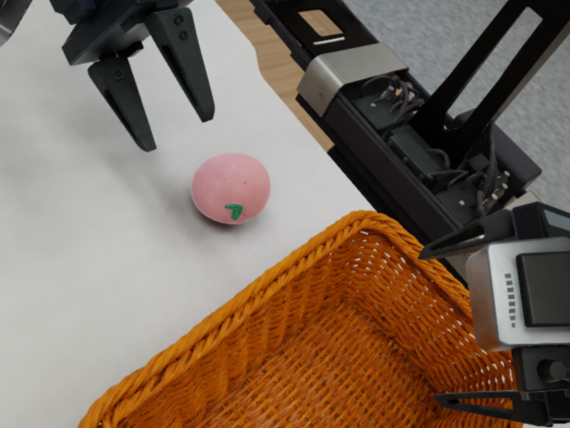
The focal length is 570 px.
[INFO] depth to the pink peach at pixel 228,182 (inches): 19.1
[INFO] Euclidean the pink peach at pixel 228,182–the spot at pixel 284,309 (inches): 4.8
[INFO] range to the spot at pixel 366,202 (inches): 23.6
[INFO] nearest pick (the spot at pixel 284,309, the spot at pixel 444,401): spot at pixel 444,401
